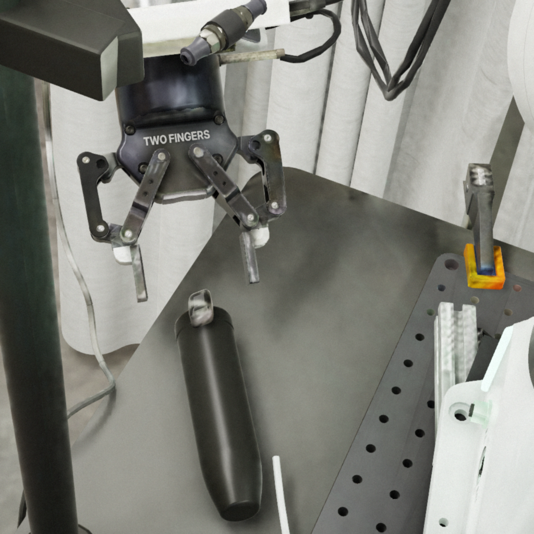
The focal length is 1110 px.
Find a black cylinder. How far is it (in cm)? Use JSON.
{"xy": [214, 369], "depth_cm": 73.1}
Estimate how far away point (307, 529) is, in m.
0.704
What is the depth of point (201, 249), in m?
1.507
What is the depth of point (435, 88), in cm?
128.1
